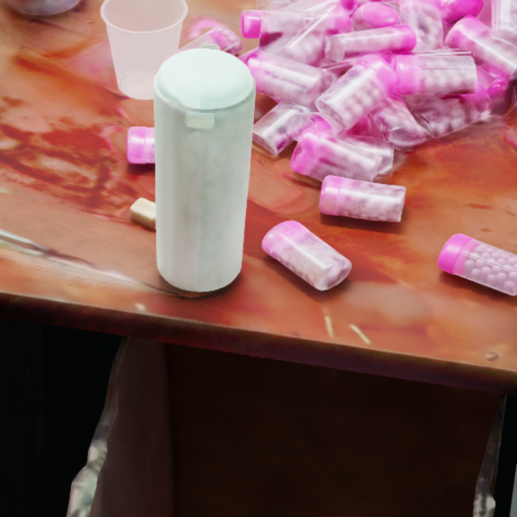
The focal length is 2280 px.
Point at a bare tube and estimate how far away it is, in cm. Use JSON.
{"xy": [349, 201], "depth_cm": 171.8}
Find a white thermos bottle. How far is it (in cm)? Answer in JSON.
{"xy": [210, 246], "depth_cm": 162.3}
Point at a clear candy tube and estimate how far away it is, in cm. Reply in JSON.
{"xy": [497, 263], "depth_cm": 165.9}
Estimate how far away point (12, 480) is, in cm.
205.1
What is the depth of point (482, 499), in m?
1.619
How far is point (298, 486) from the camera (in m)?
1.953
